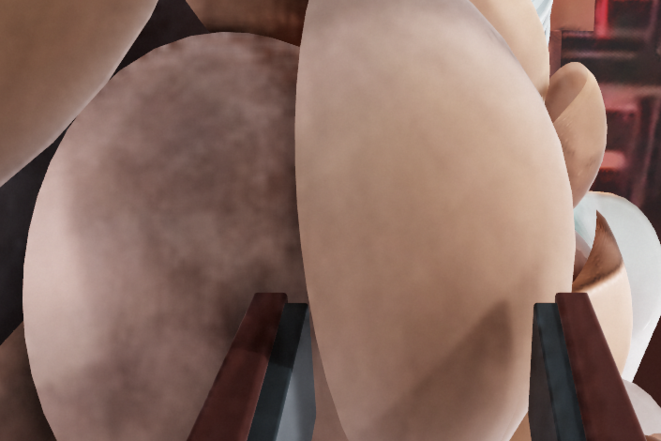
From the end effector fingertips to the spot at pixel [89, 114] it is 6 centimeters.
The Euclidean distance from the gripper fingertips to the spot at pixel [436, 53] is 4 centimeters.
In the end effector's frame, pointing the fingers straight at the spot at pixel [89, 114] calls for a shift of 5 centimeters left and 3 centimeters up.
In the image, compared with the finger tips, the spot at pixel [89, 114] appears higher.
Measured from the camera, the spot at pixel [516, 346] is 12 centimeters away.
